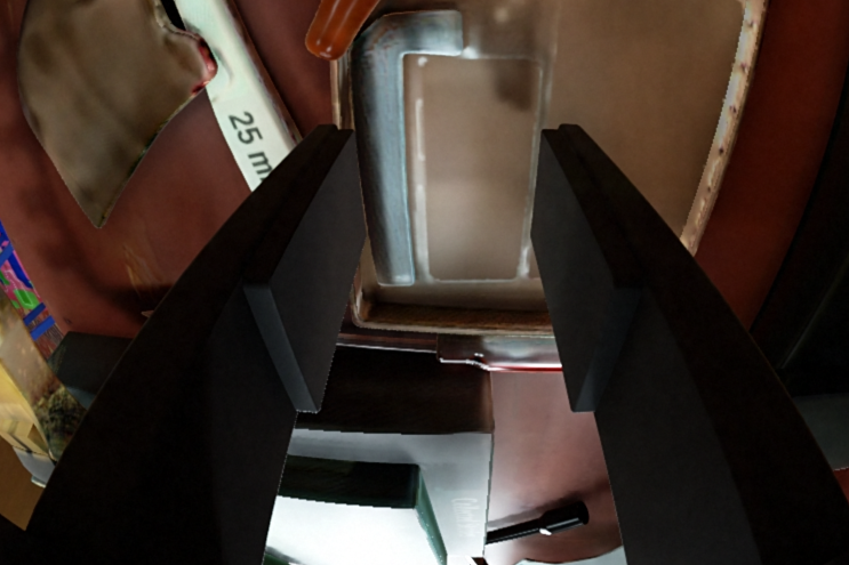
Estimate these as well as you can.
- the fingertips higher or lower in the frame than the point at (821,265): Higher.
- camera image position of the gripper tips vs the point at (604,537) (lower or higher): Higher.
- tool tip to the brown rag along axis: 18 millimetres.
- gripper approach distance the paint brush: 18 millimetres.
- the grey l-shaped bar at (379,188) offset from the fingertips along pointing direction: 20 millimetres.
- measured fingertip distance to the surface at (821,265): 112 millimetres.
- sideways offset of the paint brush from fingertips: Left: 45 millimetres.
